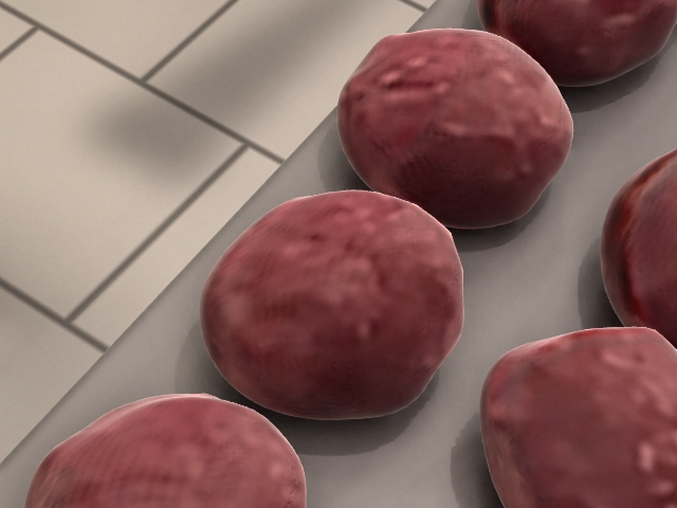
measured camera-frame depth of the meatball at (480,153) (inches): 16.9
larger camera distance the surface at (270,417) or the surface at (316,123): surface at (316,123)
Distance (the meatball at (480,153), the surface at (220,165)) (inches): 48.7
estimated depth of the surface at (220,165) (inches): 65.0
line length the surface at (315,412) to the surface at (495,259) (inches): 3.5
